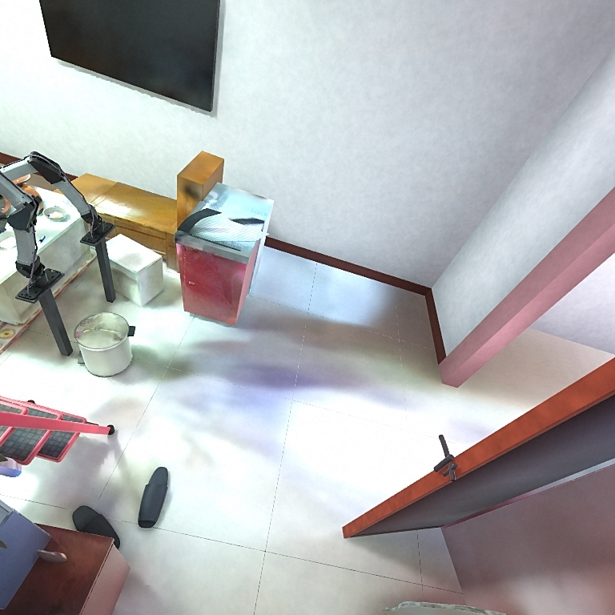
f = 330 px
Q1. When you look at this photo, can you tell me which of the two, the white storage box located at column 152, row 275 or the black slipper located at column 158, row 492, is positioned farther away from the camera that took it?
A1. The white storage box

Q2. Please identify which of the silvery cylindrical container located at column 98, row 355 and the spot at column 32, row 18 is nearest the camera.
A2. The silvery cylindrical container located at column 98, row 355

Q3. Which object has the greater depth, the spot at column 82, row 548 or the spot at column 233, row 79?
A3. The spot at column 233, row 79

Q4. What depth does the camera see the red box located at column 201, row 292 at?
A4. 216 centimeters

